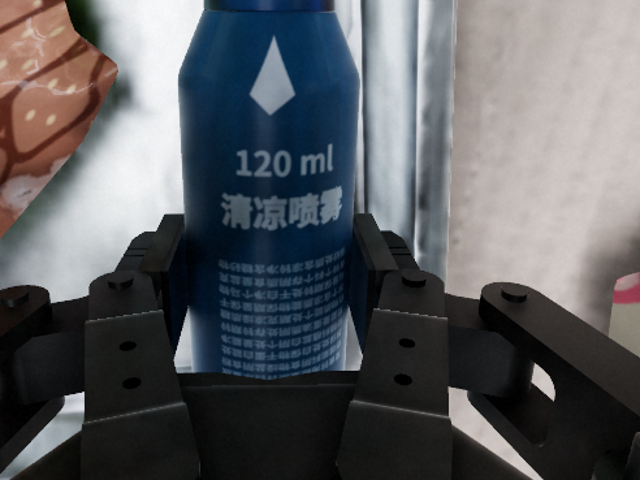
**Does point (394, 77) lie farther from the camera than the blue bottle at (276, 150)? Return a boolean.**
True

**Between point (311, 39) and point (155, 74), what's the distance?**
About 5.7 cm.

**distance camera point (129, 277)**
About 11.2 cm.

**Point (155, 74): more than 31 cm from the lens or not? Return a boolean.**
False

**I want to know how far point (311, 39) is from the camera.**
About 11.5 cm.

